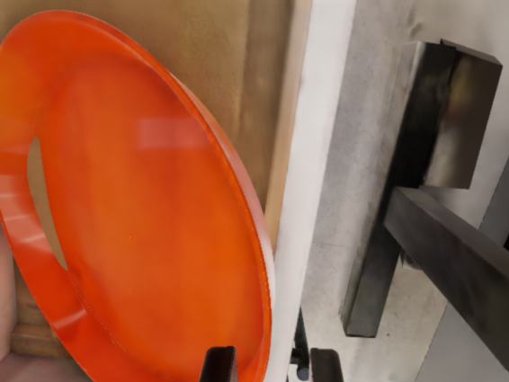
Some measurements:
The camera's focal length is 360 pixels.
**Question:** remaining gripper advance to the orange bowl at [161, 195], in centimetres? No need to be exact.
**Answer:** 7 cm.

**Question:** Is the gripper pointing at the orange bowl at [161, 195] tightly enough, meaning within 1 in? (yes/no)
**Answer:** No.

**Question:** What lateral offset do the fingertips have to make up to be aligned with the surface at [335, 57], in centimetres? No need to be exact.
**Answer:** Right: 2 cm.

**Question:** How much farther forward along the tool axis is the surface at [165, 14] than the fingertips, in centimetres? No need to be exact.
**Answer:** 11 cm.

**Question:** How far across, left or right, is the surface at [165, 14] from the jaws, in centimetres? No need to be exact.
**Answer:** Left: 5 cm.

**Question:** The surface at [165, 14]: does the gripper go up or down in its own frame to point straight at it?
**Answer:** Up.

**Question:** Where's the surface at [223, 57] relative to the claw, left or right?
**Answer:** Left.

